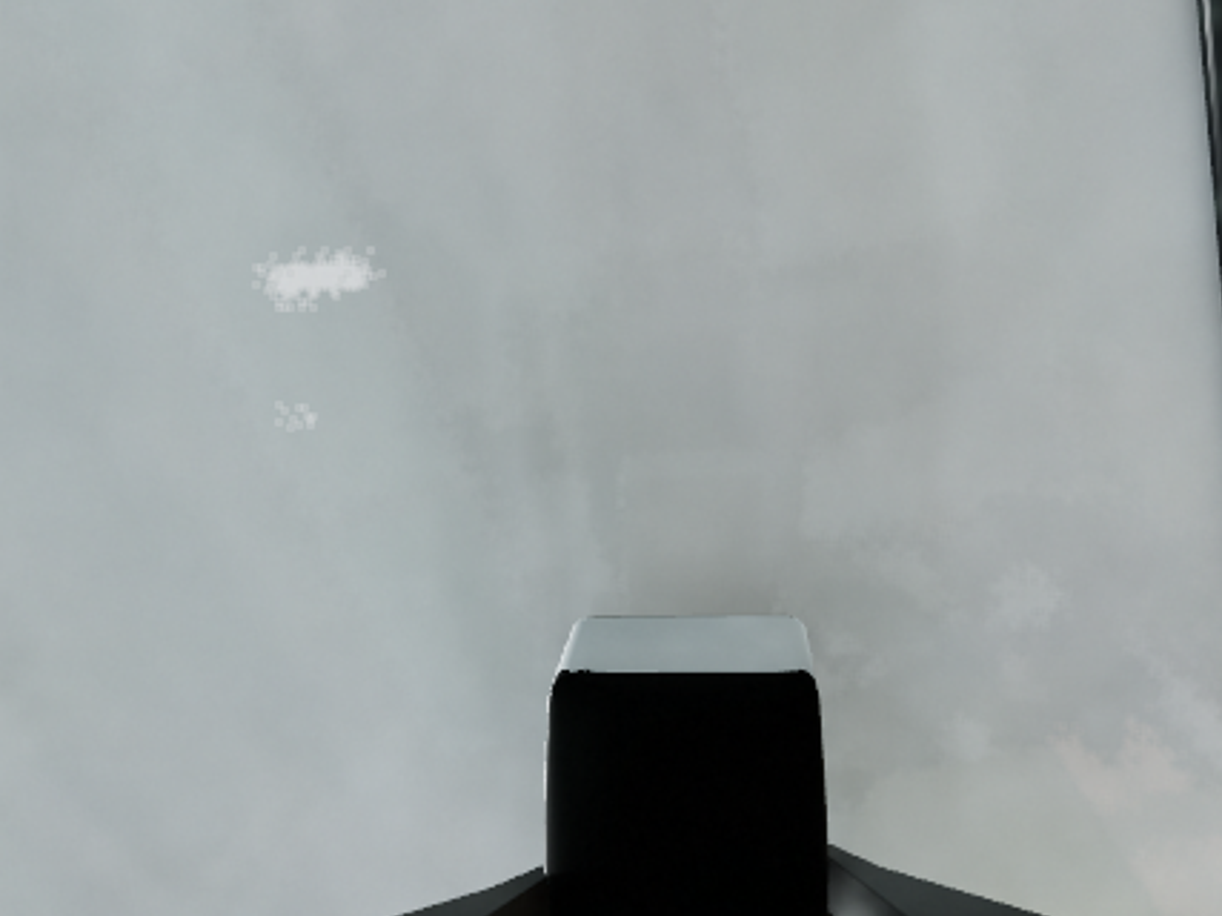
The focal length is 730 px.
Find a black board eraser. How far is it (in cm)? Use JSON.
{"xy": [676, 822], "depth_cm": 12.7}
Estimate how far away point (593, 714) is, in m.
0.13
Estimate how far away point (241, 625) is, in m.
0.20
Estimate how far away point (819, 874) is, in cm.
13.4
